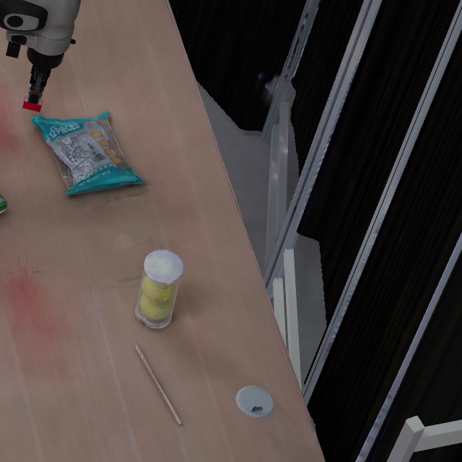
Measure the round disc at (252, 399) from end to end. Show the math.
Physical size ≈ 7.6 cm
Endpoints: (237, 392), (272, 410)
Size in pixels = √((272 - 237)² + (410 - 392)²) = 39 px
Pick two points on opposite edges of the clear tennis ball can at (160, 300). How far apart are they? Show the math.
Physical size ≈ 7.4 cm
Endpoints: (137, 295), (174, 304)
Size in pixels = √((174 - 137)² + (304 - 295)²) = 38 px
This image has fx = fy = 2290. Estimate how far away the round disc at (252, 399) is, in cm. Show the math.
Depth = focal length · physical size / size in pixels = 2290 · 7.6 / 39 = 446.3 cm
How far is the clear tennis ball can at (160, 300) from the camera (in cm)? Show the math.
Depth = focal length · physical size / size in pixels = 2290 · 7.4 / 38 = 445.9 cm
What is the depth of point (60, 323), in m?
4.49
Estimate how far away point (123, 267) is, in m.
4.61
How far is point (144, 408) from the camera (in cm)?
439.1
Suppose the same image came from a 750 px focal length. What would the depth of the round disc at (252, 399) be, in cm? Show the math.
Depth = focal length · physical size / size in pixels = 750 · 7.6 / 39 = 146.2 cm
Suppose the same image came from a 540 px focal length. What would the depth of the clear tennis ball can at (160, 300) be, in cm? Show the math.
Depth = focal length · physical size / size in pixels = 540 · 7.4 / 38 = 105.2 cm
